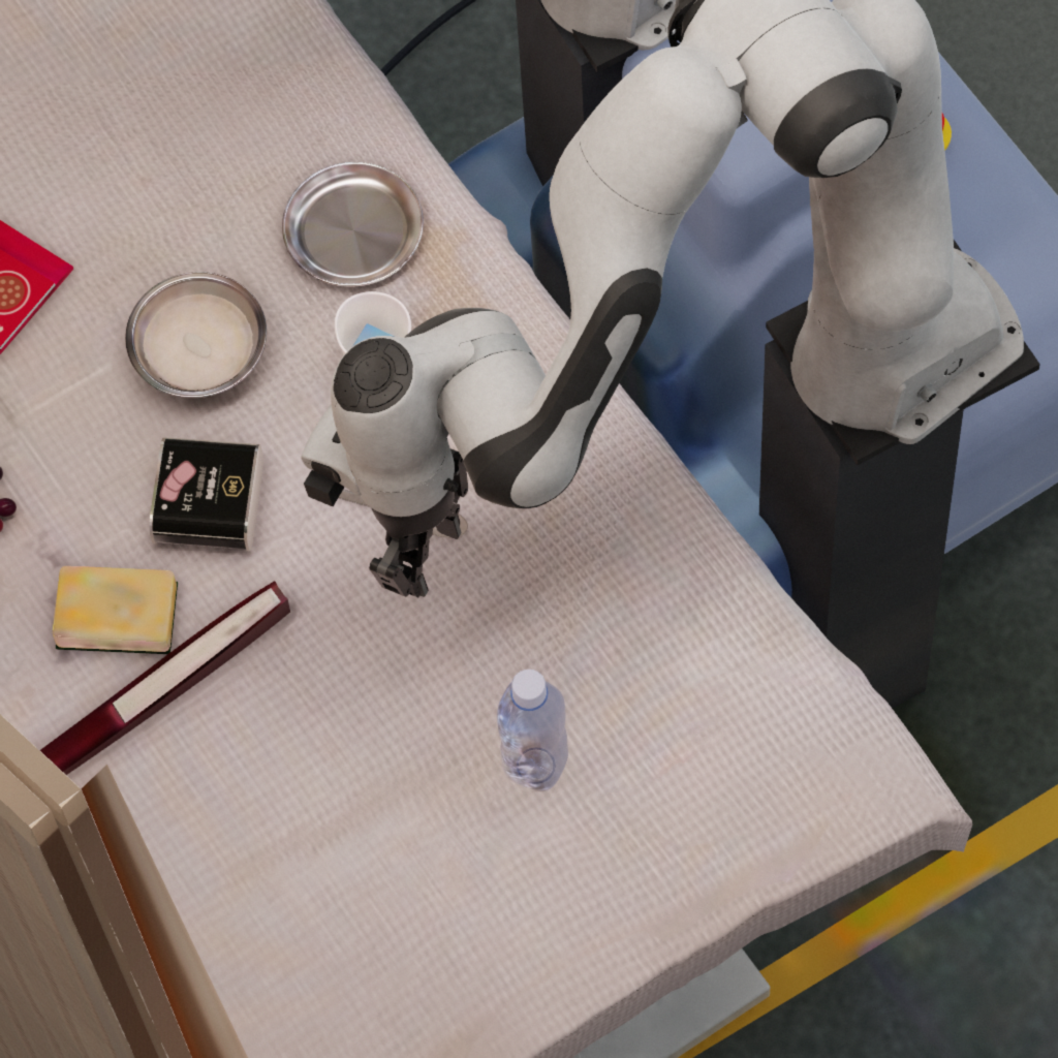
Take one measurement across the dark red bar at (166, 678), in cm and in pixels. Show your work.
Actual span ≈ 3.8 cm
Edge pixels: (155, 663), (179, 696)
Span in the image = sqrt((179 - 155)^2 + (696 - 663)^2) = 41 px
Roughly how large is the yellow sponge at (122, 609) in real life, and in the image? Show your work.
Actual span ≈ 11.0 cm
Edge pixels: (56, 607), (174, 612)
Span in the image = sqrt((174 - 56)^2 + (612 - 607)^2) = 118 px
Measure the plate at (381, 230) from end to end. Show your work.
Actual span ≈ 13.8 cm
Edge pixels: (282, 224), (423, 224)
Span in the image = 423 - 282 = 141 px
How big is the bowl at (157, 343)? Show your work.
Actual span ≈ 13.5 cm
Edge pixels: (125, 334), (266, 334)
Span in the image = 266 - 125 = 141 px
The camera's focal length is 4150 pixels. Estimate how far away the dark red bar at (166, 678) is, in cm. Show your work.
Depth = focal length * actual span / span in the image = 4150 * 3.8 / 41 = 384.6 cm
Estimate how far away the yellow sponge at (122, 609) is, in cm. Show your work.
Depth = focal length * actual span / span in the image = 4150 * 11.0 / 118 = 386.9 cm
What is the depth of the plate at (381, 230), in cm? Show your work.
Depth = focal length * actual span / span in the image = 4150 * 13.8 / 141 = 406.2 cm
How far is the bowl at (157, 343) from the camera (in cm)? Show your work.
Depth = focal length * actual span / span in the image = 4150 * 13.5 / 141 = 397.3 cm
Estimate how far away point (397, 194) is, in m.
4.062
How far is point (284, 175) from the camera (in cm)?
408.1
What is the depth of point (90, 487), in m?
3.946
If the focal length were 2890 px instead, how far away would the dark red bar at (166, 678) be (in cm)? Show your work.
Depth = focal length * actual span / span in the image = 2890 * 3.8 / 41 = 267.9 cm
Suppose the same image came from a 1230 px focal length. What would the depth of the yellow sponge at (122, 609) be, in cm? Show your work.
Depth = focal length * actual span / span in the image = 1230 * 11.0 / 118 = 114.7 cm
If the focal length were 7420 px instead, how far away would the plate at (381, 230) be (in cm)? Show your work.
Depth = focal length * actual span / span in the image = 7420 * 13.8 / 141 = 726.2 cm
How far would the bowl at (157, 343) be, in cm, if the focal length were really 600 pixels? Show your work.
Depth = focal length * actual span / span in the image = 600 * 13.5 / 141 = 57.4 cm
